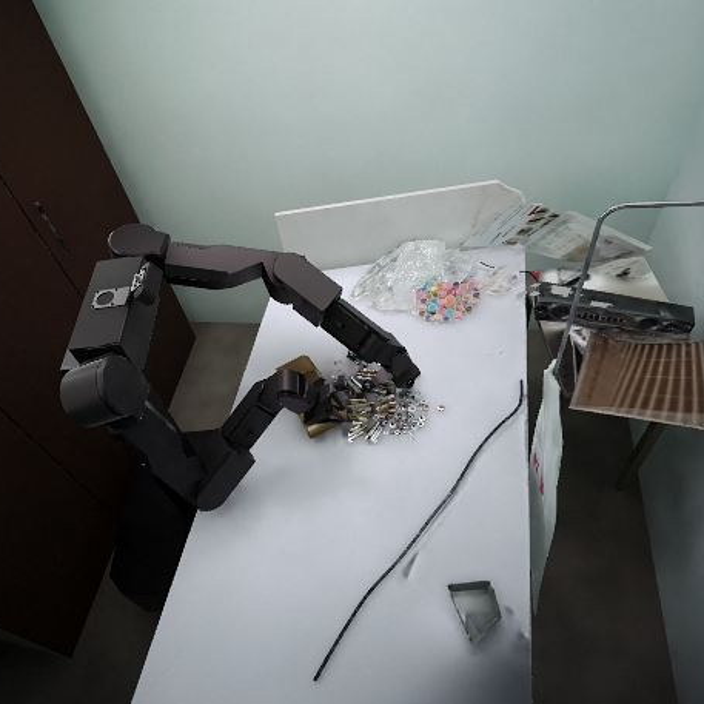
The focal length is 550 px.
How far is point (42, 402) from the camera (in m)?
1.755
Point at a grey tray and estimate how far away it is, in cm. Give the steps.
Position in the image: (470, 606)
Edges: (459, 614), (495, 599)
Size in pixels = sqrt((495 - 459)^2 + (614 - 599)^2) = 39 px
Real size ≈ 7.8 cm
Distance = focal length * real size / size in pixels = 550 * 7.8 / 39 = 110.0 cm
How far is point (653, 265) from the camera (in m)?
1.880
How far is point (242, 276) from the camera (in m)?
1.323
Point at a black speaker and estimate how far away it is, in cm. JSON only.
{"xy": [644, 319], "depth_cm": 142.6}
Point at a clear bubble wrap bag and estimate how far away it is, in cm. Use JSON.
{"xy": [385, 284], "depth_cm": 167.1}
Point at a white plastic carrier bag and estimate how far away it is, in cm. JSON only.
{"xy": [543, 476], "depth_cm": 120.1}
